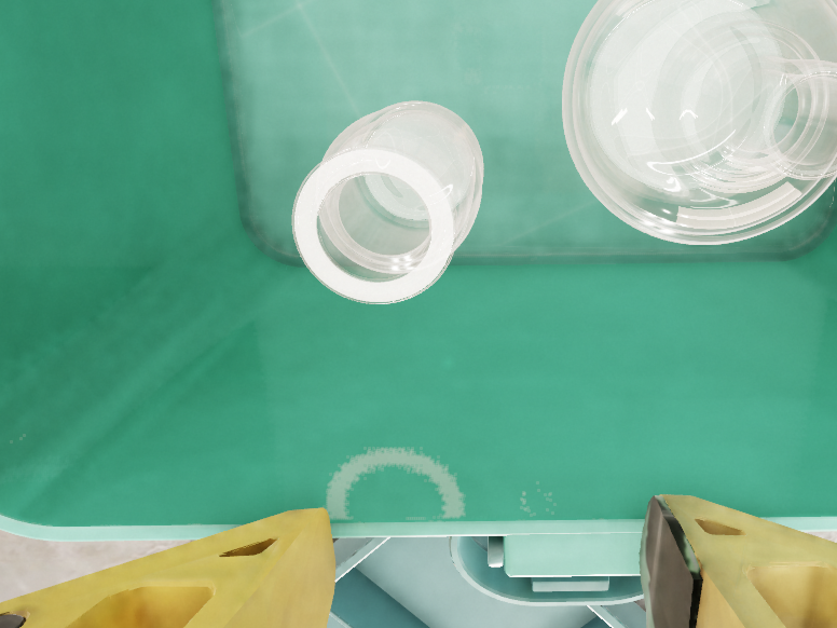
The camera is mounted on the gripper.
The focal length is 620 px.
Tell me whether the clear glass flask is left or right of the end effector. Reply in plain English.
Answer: My answer: right.
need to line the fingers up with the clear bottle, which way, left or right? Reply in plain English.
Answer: Left.
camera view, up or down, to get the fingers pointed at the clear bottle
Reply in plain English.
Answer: Up from the camera's view.
